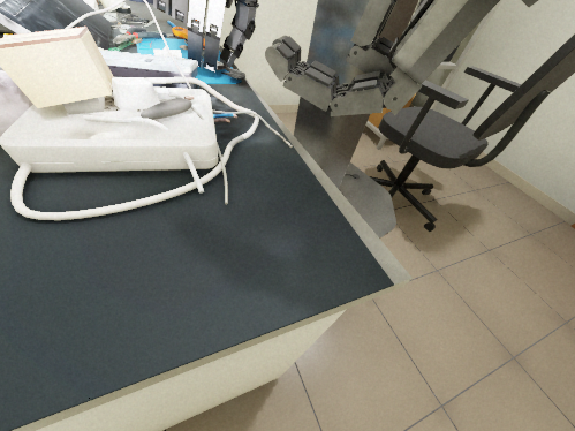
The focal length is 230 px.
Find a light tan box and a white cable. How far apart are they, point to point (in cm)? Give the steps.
Light tan box: at (62, 55), depth ≈ 23.3 cm
White cable: at (16, 203), depth ≈ 22.3 cm
Difference in the image plane ≈ 15.7 cm
Depth difference = 23.3 - 22.3 = 1.0 cm
Distance = sqrt(difference in the image plane^2 + depth difference^2) = sqrt(15.7^2 + 1.0^2) = 15.7 cm
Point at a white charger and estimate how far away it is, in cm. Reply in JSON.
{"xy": [137, 99], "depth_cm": 28.9}
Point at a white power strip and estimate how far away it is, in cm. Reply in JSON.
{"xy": [55, 149], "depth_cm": 24.3}
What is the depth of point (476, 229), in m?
1.459
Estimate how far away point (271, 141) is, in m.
0.372
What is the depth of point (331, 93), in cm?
23.7
